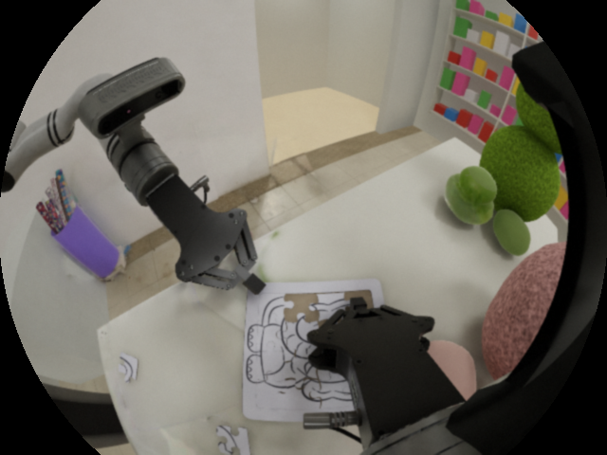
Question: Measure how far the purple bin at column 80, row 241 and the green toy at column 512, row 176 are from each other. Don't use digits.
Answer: One thousand eight hundred eighteen millimetres

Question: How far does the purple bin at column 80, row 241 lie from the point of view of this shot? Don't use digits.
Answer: Seven hundred eighty-one millimetres

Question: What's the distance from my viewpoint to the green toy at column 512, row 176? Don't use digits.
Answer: One hundred ninety millimetres

